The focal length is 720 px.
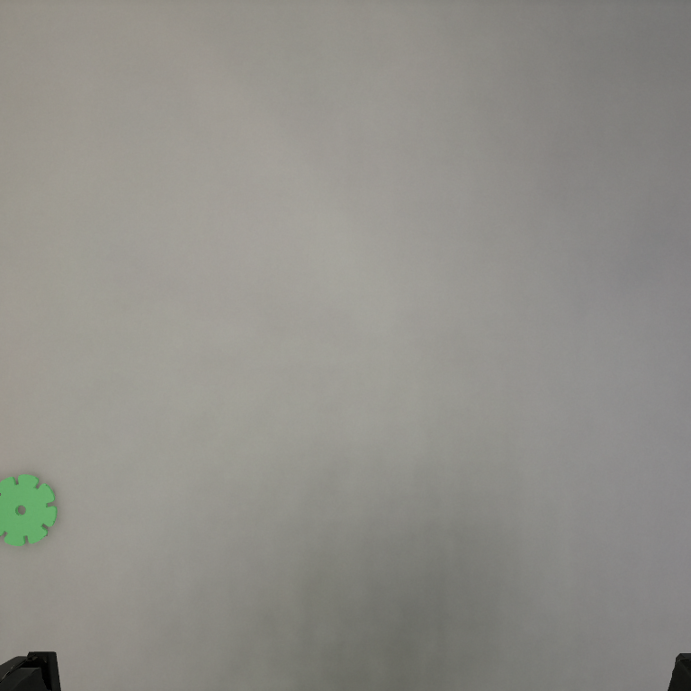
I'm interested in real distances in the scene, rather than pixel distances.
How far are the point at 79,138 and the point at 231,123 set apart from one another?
0.075 meters

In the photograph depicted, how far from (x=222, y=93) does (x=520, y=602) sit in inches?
11.04

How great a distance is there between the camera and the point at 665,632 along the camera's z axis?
0.330 meters

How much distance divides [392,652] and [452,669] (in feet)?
0.093

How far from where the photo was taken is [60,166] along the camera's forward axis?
0.349 metres

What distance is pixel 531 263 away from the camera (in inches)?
13.43

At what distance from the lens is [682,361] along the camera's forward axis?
33.7cm

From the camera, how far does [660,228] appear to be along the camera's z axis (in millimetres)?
341

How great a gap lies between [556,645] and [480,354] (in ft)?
0.454

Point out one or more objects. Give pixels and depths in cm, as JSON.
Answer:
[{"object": "green snowflake block", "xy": [43, 516], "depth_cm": 33.7}]

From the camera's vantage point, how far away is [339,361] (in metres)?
0.340

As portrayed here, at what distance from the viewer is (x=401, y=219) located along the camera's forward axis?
0.344 m

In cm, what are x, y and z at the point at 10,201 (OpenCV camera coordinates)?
(-16.3, -7.0, 34.8)

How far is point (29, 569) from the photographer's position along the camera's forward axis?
0.338 metres

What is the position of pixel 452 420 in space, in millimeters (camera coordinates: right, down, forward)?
(50, 35, 338)
